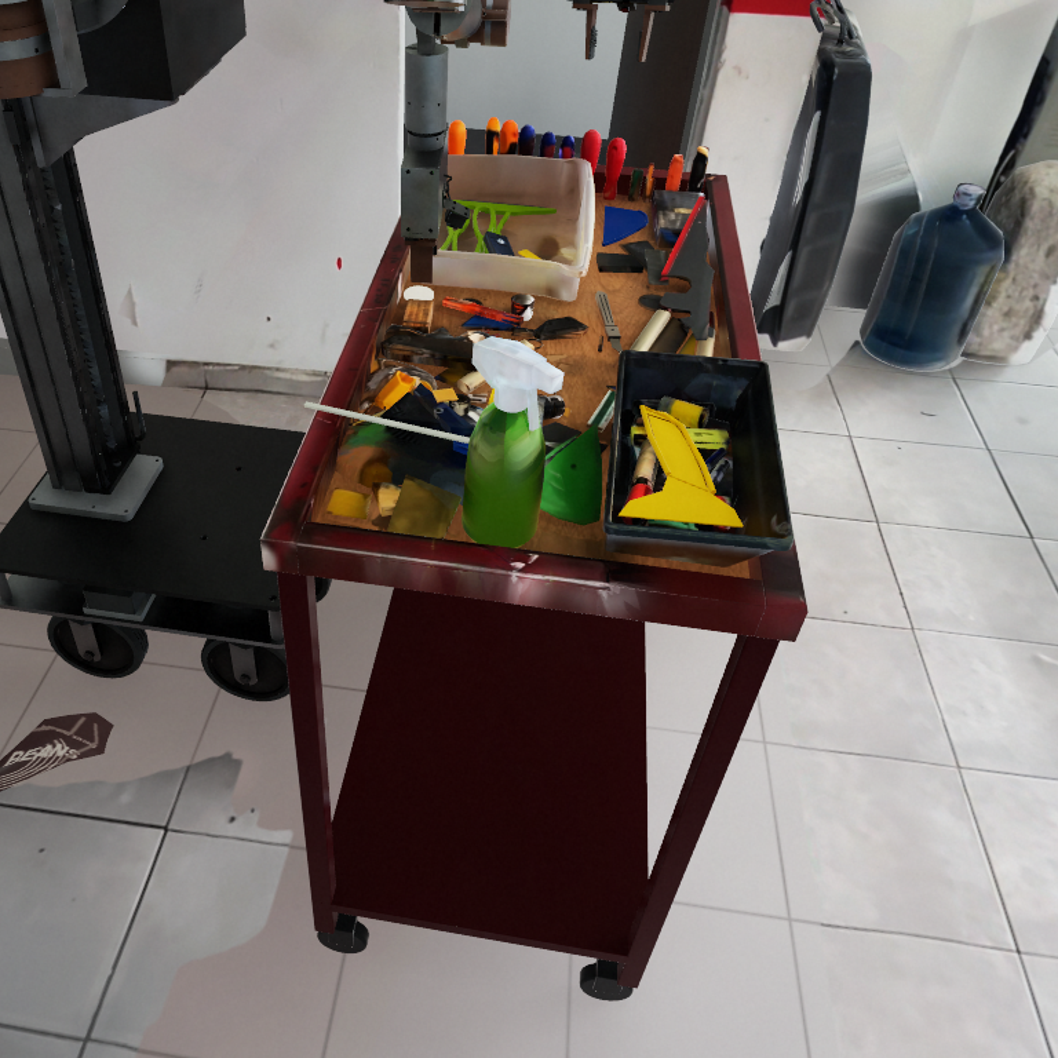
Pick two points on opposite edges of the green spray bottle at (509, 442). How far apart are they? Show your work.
Physical size ≈ 7.0 cm
Edge pixels: (469, 440), (545, 445)
Size in the image = √((545 - 469)² + (445 - 440)²) = 76 px
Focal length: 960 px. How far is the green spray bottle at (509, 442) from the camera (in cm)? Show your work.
Distance from the camera = focal length · physical size / size in the image = 960 · 7.0 / 76 = 88.4 cm
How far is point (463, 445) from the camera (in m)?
1.01
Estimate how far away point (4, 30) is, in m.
0.78
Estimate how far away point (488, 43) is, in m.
1.02
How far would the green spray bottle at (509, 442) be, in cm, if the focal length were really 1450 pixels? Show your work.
Distance from the camera = focal length · physical size / size in the image = 1450 · 7.0 / 76 = 133.6 cm
